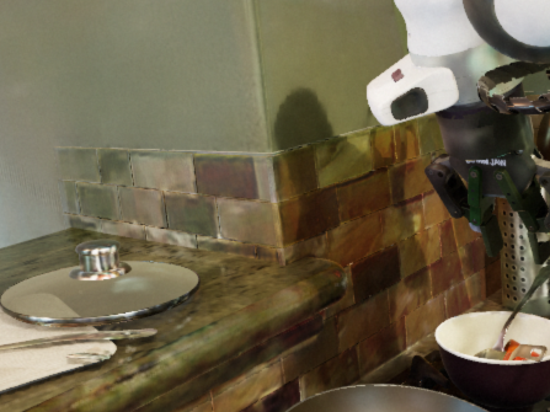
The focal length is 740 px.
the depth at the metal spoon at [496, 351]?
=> 70.0 centimeters
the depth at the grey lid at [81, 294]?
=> 65.2 centimeters
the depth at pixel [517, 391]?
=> 62.9 centimeters
